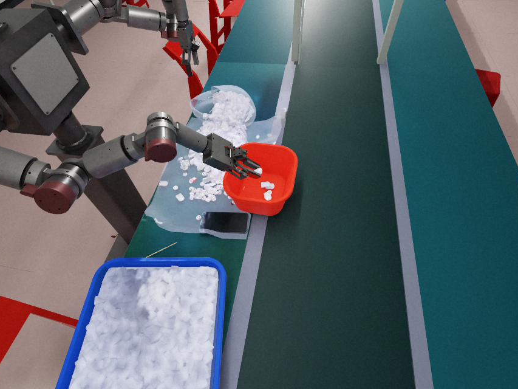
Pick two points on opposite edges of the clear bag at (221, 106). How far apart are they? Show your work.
Real size: about 28.9 cm
Edge pixels: (190, 106), (254, 106)
Size in the image = 254 - 190 = 64 px
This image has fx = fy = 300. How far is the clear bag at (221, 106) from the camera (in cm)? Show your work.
Distance = focal length * real size / size in the image = 300 * 28.9 / 64 = 135.5 cm
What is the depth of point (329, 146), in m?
1.22
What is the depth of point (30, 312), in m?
0.99
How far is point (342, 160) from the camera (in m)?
1.17
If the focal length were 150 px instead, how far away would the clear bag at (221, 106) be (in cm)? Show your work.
Distance = focal length * real size / size in the image = 150 * 28.9 / 64 = 67.7 cm
